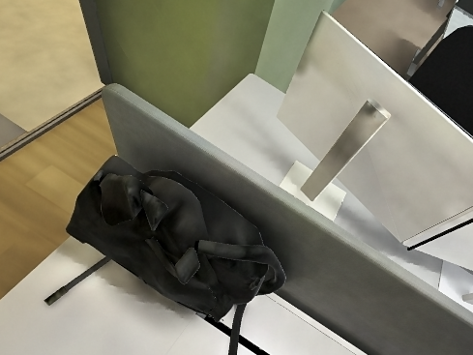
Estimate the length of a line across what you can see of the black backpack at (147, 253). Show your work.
Actual size ≈ 39.4 cm
Edges: (69, 221), (254, 297)
Apparent size = √((254 − 69)² + (297 − 221)²) = 200 px
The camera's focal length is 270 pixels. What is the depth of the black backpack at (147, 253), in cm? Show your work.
Depth = focal length × actual size ÷ apparent size = 270 × 39.4 ÷ 200 = 53.2 cm
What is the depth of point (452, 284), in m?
1.018
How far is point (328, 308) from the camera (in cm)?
75.3
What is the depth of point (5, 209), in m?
1.400
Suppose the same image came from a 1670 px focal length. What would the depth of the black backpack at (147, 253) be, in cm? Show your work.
Depth = focal length × actual size ÷ apparent size = 1670 × 39.4 ÷ 200 = 329.0 cm
